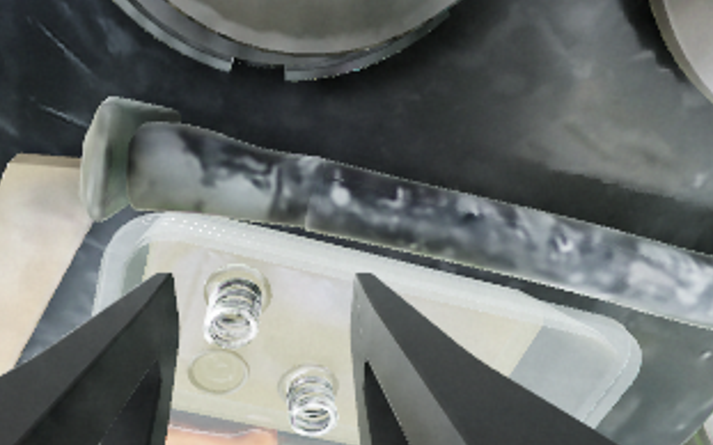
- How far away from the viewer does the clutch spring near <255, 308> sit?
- 171 millimetres.
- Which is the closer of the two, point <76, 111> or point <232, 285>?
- Going with point <76, 111>.
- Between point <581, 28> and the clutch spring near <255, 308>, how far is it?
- Roughly 135 millimetres.
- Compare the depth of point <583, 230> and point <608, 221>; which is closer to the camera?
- Closer: point <583, 230>
